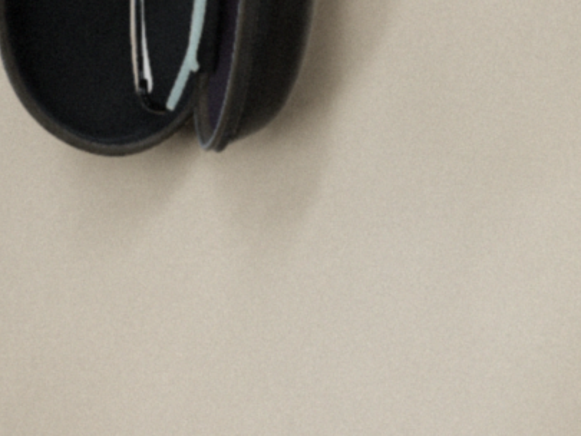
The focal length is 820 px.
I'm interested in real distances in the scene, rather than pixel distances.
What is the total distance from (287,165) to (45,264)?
0.110 metres

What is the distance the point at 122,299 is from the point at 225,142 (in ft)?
0.286

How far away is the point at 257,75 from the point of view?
0.235m

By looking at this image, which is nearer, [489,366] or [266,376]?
[489,366]

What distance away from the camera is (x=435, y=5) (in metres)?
0.267

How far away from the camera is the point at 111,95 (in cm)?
30.2

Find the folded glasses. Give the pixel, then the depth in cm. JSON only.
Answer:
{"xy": [137, 15], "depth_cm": 27.1}

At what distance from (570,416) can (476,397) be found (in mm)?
27

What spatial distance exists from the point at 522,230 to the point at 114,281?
5.95 inches

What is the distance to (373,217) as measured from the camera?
0.878ft

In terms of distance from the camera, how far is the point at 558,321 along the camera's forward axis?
0.240 meters

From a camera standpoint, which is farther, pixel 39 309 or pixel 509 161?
pixel 39 309

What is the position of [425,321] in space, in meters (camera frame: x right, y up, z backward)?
(0.043, -0.033, -0.257)

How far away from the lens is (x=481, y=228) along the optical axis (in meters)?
0.253

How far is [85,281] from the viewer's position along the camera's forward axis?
314 mm

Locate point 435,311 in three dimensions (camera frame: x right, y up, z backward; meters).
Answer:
(0.045, -0.029, -0.256)

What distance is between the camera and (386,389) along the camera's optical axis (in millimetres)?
260

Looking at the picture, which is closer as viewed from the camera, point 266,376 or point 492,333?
point 492,333
